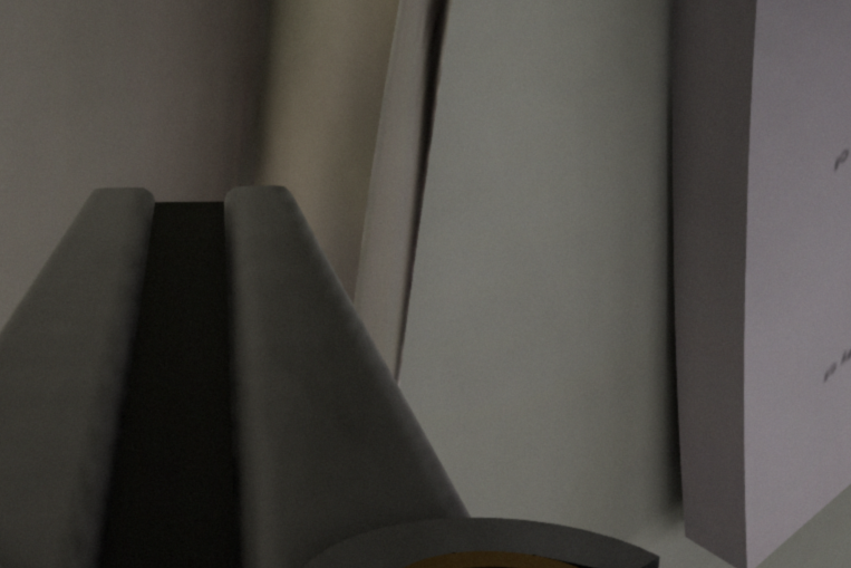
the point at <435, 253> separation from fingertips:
232 mm
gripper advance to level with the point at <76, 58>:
154 mm
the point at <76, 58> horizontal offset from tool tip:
20 mm to the left
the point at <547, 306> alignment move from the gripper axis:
77 mm to the right, 69 mm down
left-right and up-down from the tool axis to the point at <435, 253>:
47 mm to the right, 50 mm down
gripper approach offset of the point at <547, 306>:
249 mm
